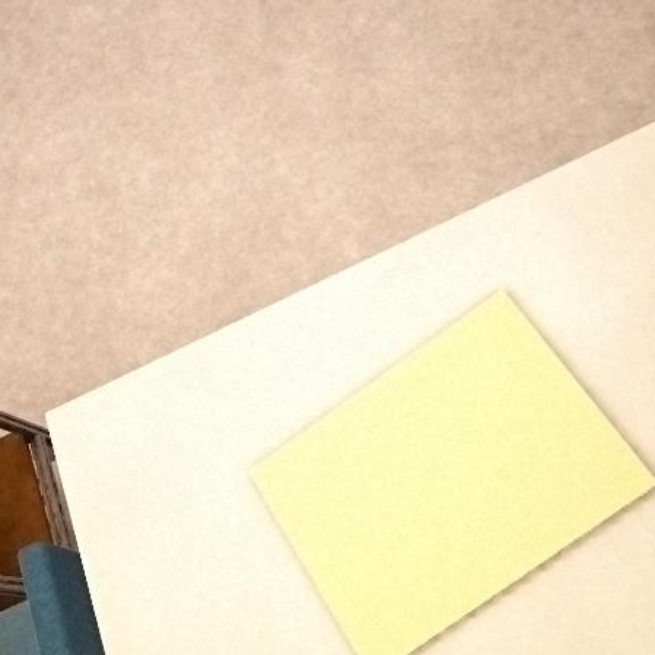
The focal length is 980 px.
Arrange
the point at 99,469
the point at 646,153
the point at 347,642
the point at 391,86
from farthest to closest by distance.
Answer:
the point at 391,86 > the point at 99,469 > the point at 646,153 > the point at 347,642

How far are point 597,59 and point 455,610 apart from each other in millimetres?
1208

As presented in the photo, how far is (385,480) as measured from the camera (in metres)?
0.846

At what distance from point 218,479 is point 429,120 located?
1.054 meters

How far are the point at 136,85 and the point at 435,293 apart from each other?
1.295m

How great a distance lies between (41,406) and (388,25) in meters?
0.971

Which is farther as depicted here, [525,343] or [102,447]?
[102,447]

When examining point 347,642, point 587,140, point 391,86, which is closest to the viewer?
point 347,642

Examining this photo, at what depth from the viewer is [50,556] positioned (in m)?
0.998

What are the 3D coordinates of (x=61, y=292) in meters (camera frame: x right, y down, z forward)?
(-0.517, -0.068, 1.899)

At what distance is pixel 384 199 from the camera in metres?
1.755

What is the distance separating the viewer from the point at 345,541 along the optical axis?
840 millimetres

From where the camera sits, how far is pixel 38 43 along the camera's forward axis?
211.8cm

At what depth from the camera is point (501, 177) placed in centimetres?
170.2

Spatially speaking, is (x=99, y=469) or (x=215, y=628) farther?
(x=99, y=469)

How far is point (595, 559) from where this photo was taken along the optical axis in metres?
0.785

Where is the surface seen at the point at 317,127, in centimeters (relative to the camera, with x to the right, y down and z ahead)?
(-1.9, -37.3, 184.2)

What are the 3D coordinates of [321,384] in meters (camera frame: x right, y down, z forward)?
(-0.005, 0.052, 0.900)

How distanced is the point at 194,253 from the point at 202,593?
41.18 inches

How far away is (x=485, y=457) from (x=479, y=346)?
98 mm

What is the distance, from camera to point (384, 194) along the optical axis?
5.766 ft

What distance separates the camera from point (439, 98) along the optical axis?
70.27 inches
